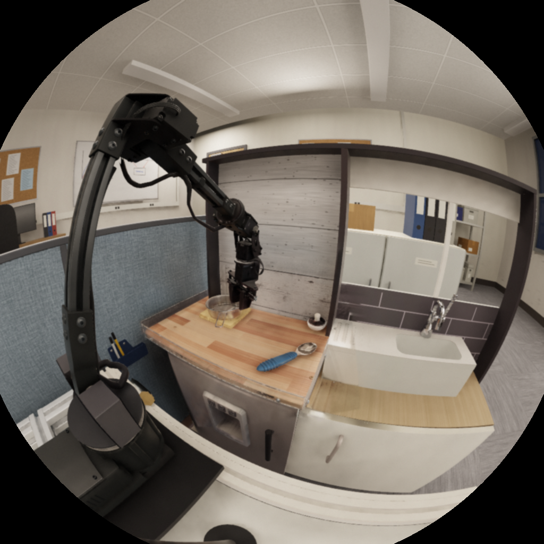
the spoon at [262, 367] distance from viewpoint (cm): 33.1
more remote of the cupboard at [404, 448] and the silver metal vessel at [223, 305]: silver metal vessel
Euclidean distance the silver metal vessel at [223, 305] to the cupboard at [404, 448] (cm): 58.6
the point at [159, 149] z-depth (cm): 16.0
